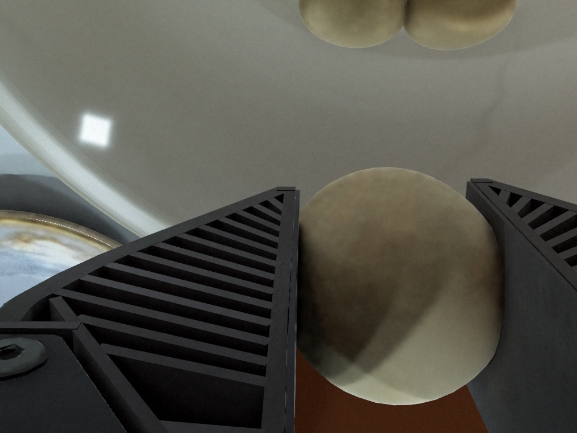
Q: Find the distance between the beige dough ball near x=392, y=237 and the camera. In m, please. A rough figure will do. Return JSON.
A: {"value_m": 0.07}
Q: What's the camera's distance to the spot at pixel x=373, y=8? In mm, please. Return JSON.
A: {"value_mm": 209}
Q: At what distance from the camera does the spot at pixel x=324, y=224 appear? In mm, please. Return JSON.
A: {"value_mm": 78}
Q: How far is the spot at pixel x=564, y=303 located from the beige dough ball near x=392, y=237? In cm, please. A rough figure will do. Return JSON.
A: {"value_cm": 2}
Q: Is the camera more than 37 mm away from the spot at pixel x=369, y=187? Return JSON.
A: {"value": true}
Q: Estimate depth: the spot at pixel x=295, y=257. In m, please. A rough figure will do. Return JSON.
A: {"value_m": 0.07}
